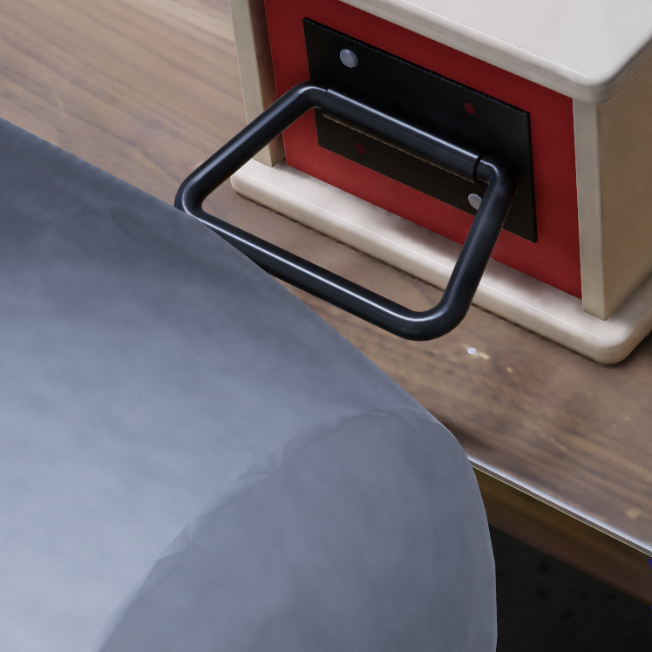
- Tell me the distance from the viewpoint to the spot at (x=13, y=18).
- approx. 103.3 centimetres
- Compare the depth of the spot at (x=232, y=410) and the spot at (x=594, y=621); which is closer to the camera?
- the spot at (x=232, y=410)
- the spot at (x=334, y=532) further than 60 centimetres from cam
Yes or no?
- no
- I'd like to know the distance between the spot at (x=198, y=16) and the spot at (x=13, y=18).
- approx. 6.4 centimetres
